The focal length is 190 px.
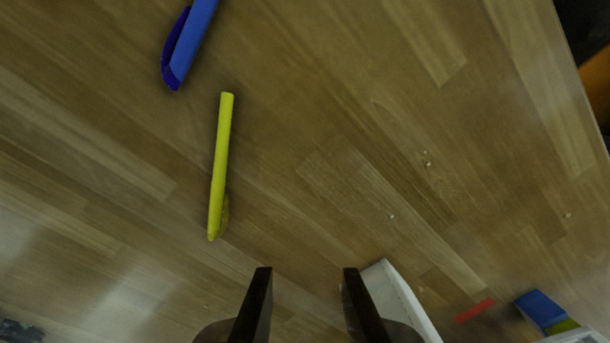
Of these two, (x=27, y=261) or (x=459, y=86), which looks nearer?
(x=459, y=86)

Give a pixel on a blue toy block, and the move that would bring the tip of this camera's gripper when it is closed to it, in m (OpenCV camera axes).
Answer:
(540, 306), offset (0.307, 0.122, 0.158)

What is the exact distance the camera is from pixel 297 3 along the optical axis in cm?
13.2

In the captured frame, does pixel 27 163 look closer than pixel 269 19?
No

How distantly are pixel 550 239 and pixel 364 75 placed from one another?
30.5cm

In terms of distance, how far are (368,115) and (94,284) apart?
0.340 metres

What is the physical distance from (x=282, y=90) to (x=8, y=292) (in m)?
0.369

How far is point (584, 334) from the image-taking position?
204 millimetres

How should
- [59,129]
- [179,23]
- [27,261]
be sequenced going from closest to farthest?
[179,23], [59,129], [27,261]

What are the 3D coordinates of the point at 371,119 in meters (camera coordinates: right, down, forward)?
(0.057, -0.045, 0.164)

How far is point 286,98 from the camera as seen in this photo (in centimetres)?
15.4

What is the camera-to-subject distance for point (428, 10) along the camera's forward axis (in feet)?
0.453

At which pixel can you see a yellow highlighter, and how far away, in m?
(221, 137), 0.152 m

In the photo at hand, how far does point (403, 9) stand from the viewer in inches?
5.39

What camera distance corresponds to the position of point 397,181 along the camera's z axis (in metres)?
0.188

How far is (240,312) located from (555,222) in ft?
1.146

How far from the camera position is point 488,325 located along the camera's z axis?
0.290m

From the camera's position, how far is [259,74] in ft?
0.480

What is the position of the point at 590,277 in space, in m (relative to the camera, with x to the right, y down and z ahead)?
(0.392, 0.146, 0.263)
